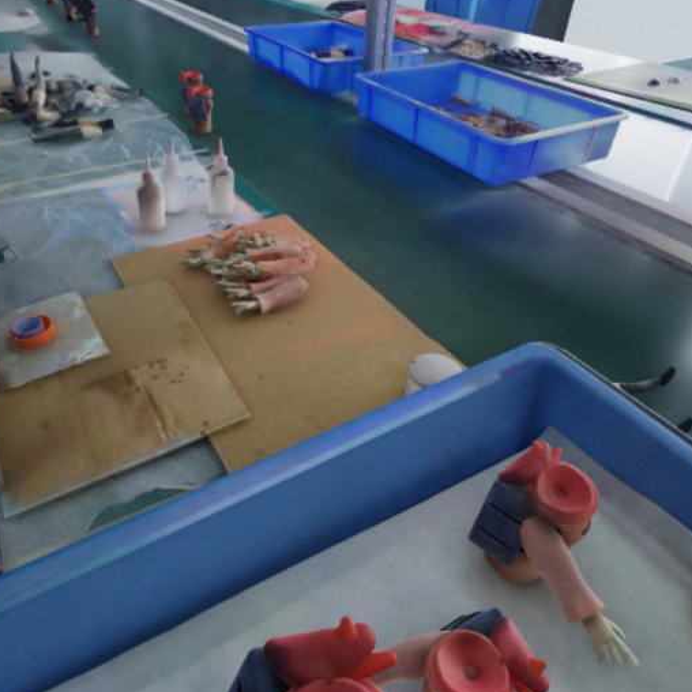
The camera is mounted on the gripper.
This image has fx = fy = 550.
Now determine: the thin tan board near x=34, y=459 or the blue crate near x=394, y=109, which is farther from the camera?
The blue crate
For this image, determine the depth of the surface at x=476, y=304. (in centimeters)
63 centimeters
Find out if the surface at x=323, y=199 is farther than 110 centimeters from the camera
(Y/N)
N
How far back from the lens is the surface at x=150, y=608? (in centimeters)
30 centimeters
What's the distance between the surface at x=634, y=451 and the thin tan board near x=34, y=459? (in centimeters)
42 centimeters
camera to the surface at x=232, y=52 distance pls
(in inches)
61 inches
